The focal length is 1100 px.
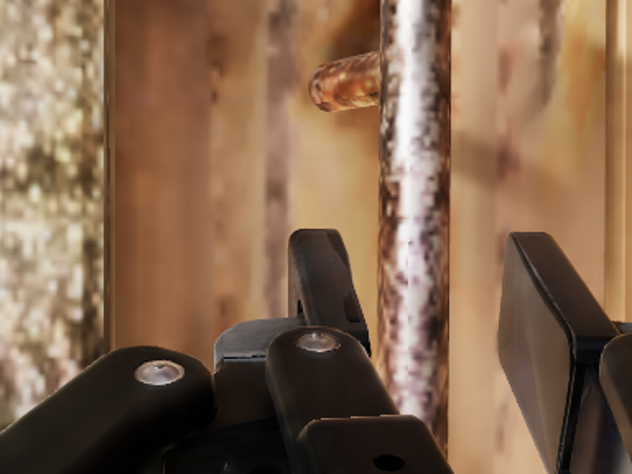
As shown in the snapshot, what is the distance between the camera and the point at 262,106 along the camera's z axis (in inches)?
8.12

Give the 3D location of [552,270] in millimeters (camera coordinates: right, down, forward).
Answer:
(33, 5, 155)

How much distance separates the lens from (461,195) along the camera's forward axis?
0.23 m

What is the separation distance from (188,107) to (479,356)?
84 mm

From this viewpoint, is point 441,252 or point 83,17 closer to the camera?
point 83,17

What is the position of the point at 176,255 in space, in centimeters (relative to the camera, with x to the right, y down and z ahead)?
(-2.5, 0.3, 19.7)

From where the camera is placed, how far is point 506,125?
23.9 cm

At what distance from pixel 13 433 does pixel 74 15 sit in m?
0.07

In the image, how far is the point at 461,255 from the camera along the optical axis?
0.763 feet

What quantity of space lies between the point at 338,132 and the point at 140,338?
57 millimetres

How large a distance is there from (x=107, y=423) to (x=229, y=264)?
0.10 meters

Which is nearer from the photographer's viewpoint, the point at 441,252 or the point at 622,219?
the point at 441,252

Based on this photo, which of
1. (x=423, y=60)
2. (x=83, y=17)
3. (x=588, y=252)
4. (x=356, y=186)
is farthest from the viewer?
(x=588, y=252)

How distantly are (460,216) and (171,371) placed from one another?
124mm

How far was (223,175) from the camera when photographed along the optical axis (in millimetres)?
202

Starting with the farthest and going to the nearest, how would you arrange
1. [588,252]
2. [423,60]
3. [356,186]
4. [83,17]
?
1. [588,252]
2. [356,186]
3. [423,60]
4. [83,17]

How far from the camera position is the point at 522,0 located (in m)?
0.24

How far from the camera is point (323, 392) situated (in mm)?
115

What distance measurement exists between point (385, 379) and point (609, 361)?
60mm

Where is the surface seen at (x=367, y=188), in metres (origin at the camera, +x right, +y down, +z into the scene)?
(0.010, -0.010, 0.220)

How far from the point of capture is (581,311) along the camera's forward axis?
14.4 cm

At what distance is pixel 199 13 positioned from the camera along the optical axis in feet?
0.65
